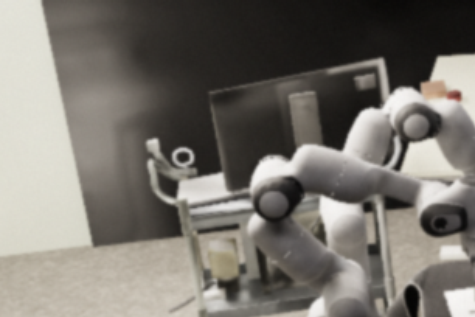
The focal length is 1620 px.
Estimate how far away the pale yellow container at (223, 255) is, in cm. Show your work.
Actual span ≈ 13.6 cm
Opposite edges: (221, 239), (226, 278)
Apparent span = √((226 − 221)² + (278 − 239)²) = 39 px
Depth = focal length × actual span ÷ apparent span = 1620 × 13.6 ÷ 39 = 564.9 cm
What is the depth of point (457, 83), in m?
6.10
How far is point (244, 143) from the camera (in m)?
5.21
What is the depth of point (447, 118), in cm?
420.4
